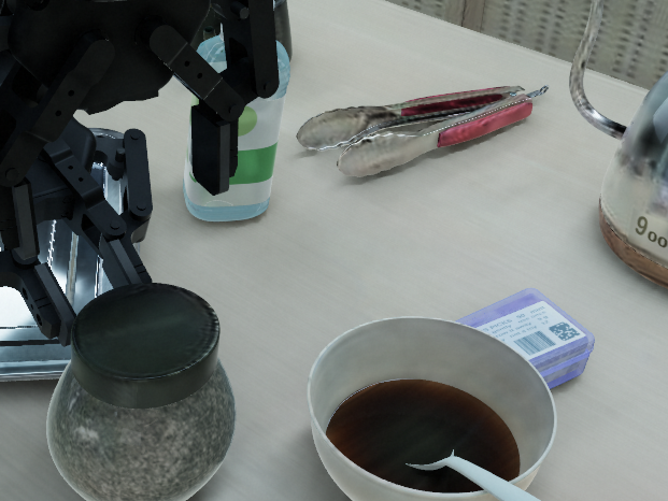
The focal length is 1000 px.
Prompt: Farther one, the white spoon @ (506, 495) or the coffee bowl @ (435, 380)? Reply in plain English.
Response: The coffee bowl is farther.

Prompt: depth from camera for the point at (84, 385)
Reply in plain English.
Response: It's about 436 mm away.

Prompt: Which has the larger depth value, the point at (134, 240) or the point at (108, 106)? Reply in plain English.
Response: Probably the point at (134, 240).

